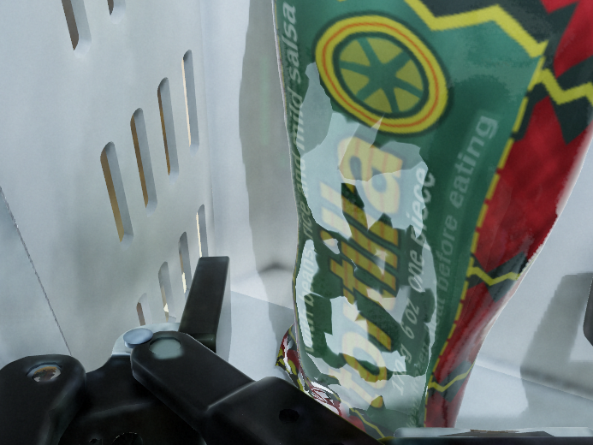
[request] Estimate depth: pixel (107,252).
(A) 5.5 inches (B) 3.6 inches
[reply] A
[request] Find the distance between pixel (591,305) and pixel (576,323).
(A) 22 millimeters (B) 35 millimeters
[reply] B
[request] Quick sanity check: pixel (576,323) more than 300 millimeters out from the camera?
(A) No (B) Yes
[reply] A
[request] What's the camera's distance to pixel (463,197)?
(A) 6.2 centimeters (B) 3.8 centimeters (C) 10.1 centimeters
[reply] C
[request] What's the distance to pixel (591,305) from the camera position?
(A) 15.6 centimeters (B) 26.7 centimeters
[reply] A
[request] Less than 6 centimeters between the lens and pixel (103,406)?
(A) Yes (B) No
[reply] B
